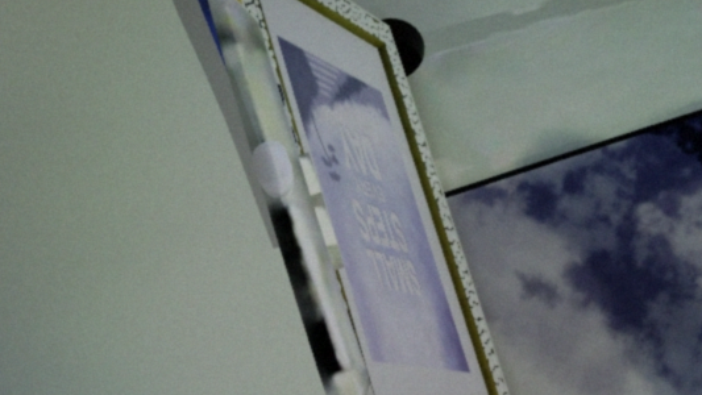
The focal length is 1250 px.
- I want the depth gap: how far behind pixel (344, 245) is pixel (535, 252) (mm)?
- Approx. 171 millimeters.
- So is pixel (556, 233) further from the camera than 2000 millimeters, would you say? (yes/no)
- No.
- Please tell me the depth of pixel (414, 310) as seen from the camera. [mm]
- Approx. 815 millimeters.
